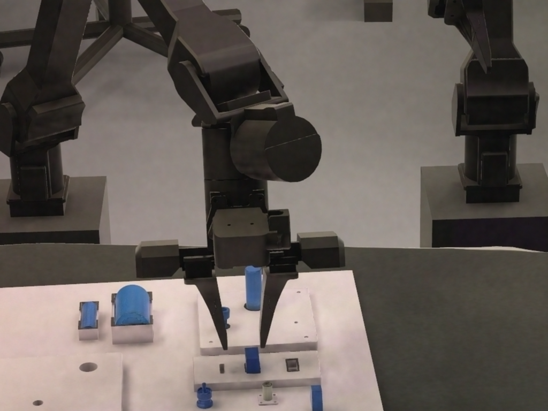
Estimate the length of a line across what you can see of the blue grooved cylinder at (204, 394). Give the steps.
Physical span ≈ 2.4 cm
Opposite edges: (204, 382), (204, 408)
Span in pixels = 408 - 382 = 26 px
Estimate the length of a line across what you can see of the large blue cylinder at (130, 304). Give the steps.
Physical span ≈ 3.2 cm
Opposite edges: (115, 304), (149, 304)
Span in pixels = 149 - 115 = 34 px
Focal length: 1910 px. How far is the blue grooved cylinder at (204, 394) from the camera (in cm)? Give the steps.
Distance from the camera = focal length * physical span / span in pixels = 1910 * 2.4 / 26 = 176.3 cm
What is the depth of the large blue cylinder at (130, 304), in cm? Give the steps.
Distance from the camera = focal length * physical span / span in pixels = 1910 * 3.2 / 34 = 179.8 cm
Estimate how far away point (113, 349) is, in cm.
181.1
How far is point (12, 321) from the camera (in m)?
1.866
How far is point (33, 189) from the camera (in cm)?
207.8
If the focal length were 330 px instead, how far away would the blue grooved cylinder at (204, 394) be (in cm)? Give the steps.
Distance from the camera = focal length * physical span / span in pixels = 330 * 2.4 / 26 = 30.5 cm
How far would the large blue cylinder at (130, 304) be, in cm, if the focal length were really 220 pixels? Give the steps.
Distance from the camera = focal length * physical span / span in pixels = 220 * 3.2 / 34 = 20.7 cm
